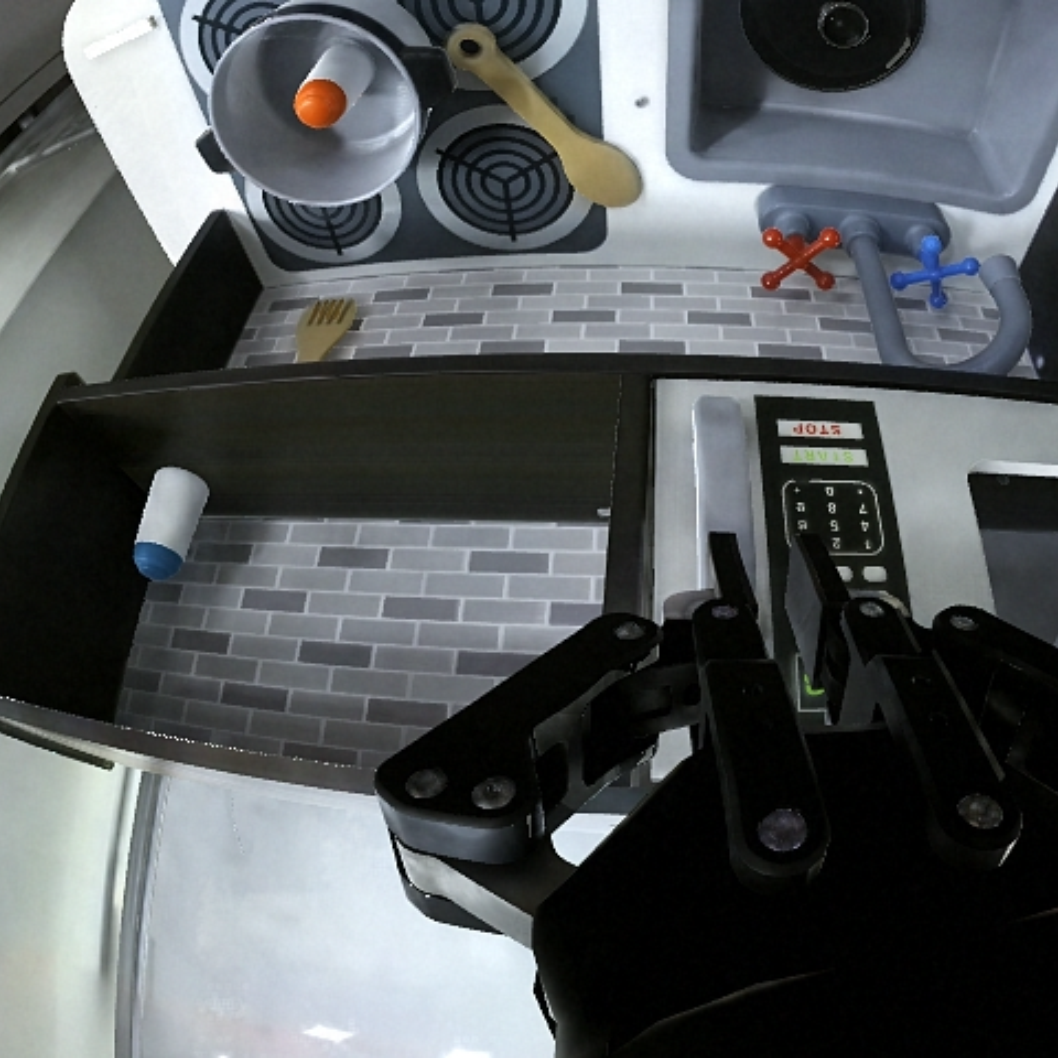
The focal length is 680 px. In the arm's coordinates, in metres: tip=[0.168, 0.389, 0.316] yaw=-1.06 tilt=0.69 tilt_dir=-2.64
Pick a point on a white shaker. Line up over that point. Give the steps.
White shaker: at (170, 530)
Spot straight below the gripper: (699, 39)
Offset right in the image ≈ -0.278 m
Offset up in the image ≈ -0.110 m
Image right, in the arm's axes = (cos(yaw), sin(yaw)) = (cos(-1.06), sin(-1.06)) = (0.489, -0.872)
Image up, in the arm's axes = (-sin(yaw), cos(yaw)) = (0.872, 0.489)
Move = offset right * image right + offset up * image up = -0.278 * (0.489, -0.872) + (-0.110) * (0.872, 0.489) = (-0.232, 0.189) m
New position = tip + move = (0.168, 0.389) + (-0.232, 0.189) = (-0.064, 0.578) m
Length of the move = sqrt((-0.232)^2 + 0.189^2) = 0.299 m
Already lined up (within 0.02 m)? 0.299 >= 0.02, so no
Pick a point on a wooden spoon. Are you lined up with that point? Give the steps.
Wooden spoon: at (605, 162)
Spot straight below the gripper: (699, 39)
Offset right in the image ≈ -0.056 m
Offset up in the image ≈ -0.073 m
Image right, in the arm's axes = (cos(yaw), sin(yaw)) = (cos(-1.06), sin(-1.06)) = (0.489, -0.872)
Image up, in the arm's axes = (-sin(yaw), cos(yaw)) = (0.872, 0.489)
Move = offset right * image right + offset up * image up = -0.056 * (0.489, -0.872) + (-0.073) * (0.872, 0.489) = (-0.091, 0.013) m
New position = tip + move = (0.168, 0.389) + (-0.091, 0.013) = (0.077, 0.402) m
Length of the move = sqrt((-0.091)^2 + 0.013^2) = 0.092 m
Lined up (within 0.02 m)? 0.092 >= 0.02, so no
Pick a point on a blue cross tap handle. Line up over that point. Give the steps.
Blue cross tap handle: at (970, 265)
Spot straight below the gripper: (699, 39)
Offset right in the image ≈ 0.171 m
Offset up in the image ≈ -0.094 m
Image right, in the arm's axes = (cos(yaw), sin(yaw)) = (cos(-1.06), sin(-1.06)) = (0.489, -0.872)
Image up, in the arm's axes = (-sin(yaw), cos(yaw)) = (0.872, 0.489)
Move = offset right * image right + offset up * image up = 0.171 * (0.489, -0.872) + (-0.094) * (0.872, 0.489) = (0.002, -0.195) m
New position = tip + move = (0.168, 0.389) + (0.002, -0.195) = (0.170, 0.194) m
Length of the move = sqrt(0.002^2 + (-0.195)^2) = 0.195 m
Already lined up (within 0.02 m)? 0.195 >= 0.02, so no
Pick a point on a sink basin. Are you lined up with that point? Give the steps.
Sink basin: at (984, 115)
Spot straight below the gripper: (699, 39)
Offset right in the image ≈ 0.214 m
Offset up in the image ≈ -0.049 m
Image right, in the arm's axes = (cos(yaw), sin(yaw)) = (cos(-1.06), sin(-1.06)) = (0.489, -0.872)
Image up, in the arm's axes = (-sin(yaw), cos(yaw)) = (0.872, 0.489)
Move = offset right * image right + offset up * image up = 0.214 * (0.489, -0.872) + (-0.049) * (0.872, 0.489) = (0.062, -0.211) m
New position = tip + move = (0.168, 0.389) + (0.062, -0.211) = (0.230, 0.178) m
Length of the move = sqrt(0.062^2 + (-0.211)^2) = 0.220 m
Lined up (within 0.02 m)? 0.220 >= 0.02, so no
